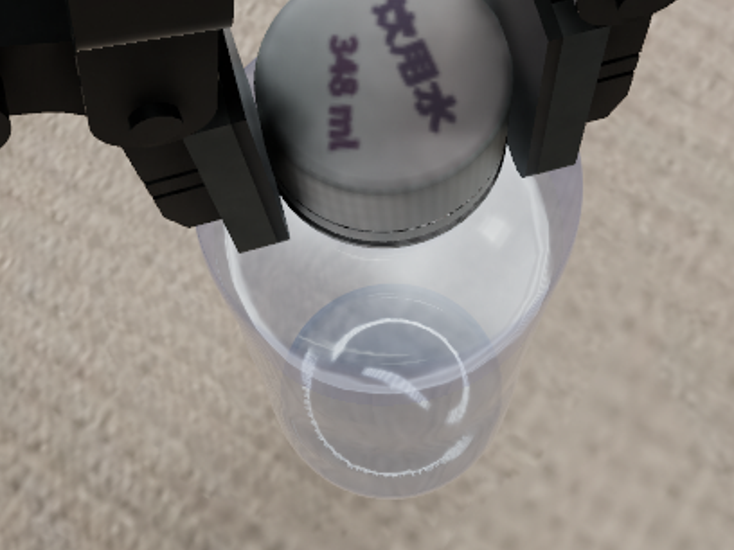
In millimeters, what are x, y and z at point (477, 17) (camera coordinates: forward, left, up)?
(148, -13, 30)

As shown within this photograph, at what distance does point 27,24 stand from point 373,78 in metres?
0.046

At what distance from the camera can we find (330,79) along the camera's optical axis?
14.7cm

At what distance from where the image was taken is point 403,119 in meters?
0.145

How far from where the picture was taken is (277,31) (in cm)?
14.9

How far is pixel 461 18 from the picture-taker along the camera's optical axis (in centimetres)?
14.8

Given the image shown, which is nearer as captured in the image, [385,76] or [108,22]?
[108,22]

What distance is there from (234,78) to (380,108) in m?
0.023

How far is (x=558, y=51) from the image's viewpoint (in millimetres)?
130

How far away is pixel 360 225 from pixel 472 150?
1.8 centimetres

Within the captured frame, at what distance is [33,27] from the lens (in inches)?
4.42

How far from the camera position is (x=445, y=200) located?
0.489 ft

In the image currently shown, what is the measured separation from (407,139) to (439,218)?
0.55 inches

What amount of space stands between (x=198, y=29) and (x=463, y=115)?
2.04 inches

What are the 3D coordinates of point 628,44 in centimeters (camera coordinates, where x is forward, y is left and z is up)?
(14.1, -2.9, 2.6)

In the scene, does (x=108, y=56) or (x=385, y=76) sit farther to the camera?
(x=385, y=76)

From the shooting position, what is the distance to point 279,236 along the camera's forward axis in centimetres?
15.6

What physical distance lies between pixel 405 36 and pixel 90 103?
4.7cm

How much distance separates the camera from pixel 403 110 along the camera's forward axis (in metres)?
0.145

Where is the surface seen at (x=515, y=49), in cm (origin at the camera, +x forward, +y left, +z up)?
(14.4, -1.7, 2.6)
